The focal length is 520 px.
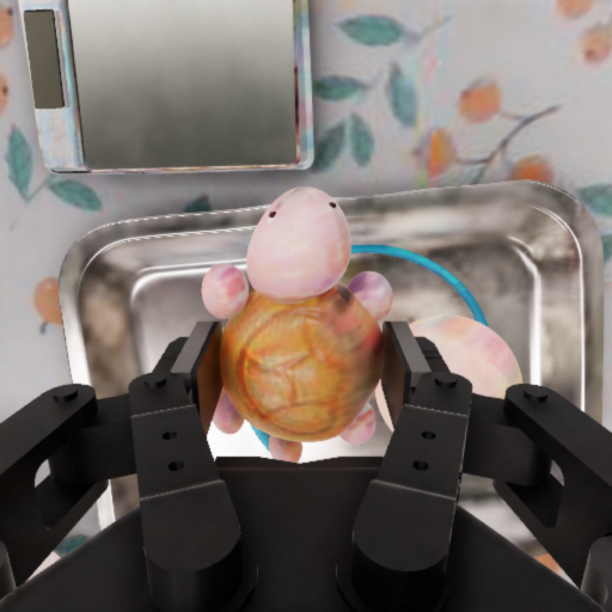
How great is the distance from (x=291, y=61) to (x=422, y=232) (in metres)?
0.096

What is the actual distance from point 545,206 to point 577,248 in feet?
0.080

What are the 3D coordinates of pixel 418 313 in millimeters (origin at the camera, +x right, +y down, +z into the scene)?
(56, 4, 260)

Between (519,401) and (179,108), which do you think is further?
(179,108)

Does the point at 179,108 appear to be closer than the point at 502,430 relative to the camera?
No

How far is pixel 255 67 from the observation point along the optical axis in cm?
22.6

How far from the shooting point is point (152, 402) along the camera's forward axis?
0.367ft

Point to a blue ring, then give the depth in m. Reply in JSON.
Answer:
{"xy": [469, 300], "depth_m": 0.255}

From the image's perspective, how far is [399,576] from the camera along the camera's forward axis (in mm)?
62

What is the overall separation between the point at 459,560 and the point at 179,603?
3.8 centimetres

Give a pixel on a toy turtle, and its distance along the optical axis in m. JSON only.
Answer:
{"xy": [289, 355], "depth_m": 0.143}

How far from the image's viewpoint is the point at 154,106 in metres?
0.230

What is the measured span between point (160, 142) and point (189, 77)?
0.101 ft

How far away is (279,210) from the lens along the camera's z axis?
0.139 meters

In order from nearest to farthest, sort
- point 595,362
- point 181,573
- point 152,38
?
1. point 181,573
2. point 152,38
3. point 595,362

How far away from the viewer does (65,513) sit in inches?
4.25

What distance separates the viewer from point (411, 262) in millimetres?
255

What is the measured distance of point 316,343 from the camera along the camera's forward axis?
5.56 inches

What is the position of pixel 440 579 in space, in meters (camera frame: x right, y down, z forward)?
(0.016, 0.033, 0.064)
